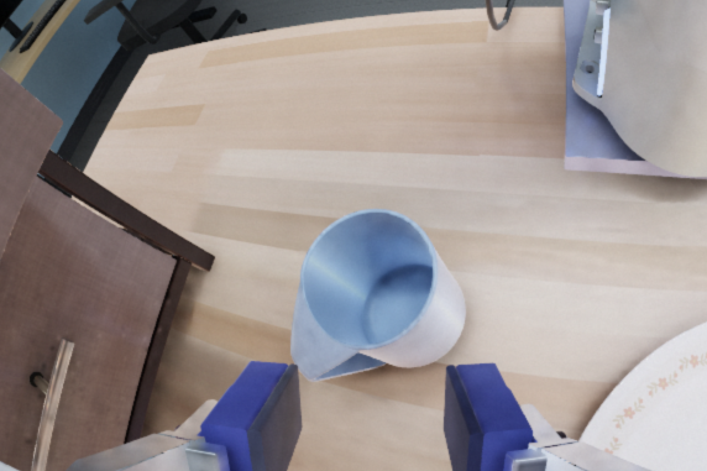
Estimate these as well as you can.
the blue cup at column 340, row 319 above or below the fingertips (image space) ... above
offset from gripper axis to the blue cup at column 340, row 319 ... 0.027 m left, 0.031 m down
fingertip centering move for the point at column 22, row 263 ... 0.240 m left, 0.002 m up
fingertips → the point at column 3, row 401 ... 0.288 m
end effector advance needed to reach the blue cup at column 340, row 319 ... 0.173 m
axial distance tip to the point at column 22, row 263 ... 0.116 m
